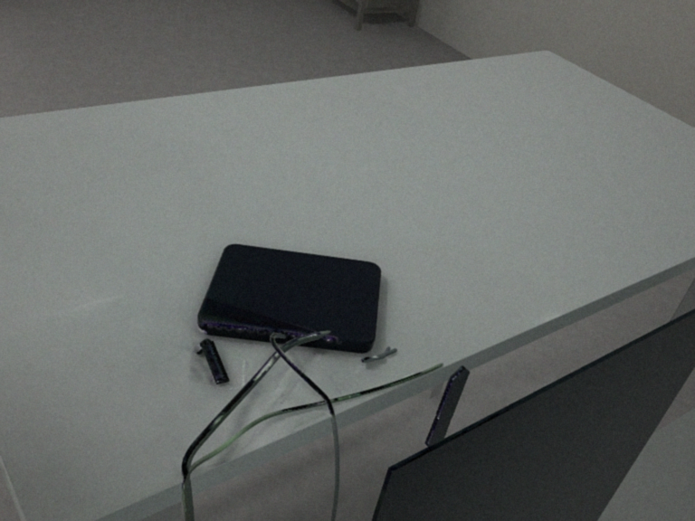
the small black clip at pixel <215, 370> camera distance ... 62.6 cm
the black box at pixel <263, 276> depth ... 72.6 cm
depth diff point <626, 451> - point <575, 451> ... 14.2 cm
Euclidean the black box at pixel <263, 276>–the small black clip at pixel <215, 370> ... 13.1 cm
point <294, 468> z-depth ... 170.4 cm
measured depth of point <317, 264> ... 75.6 cm
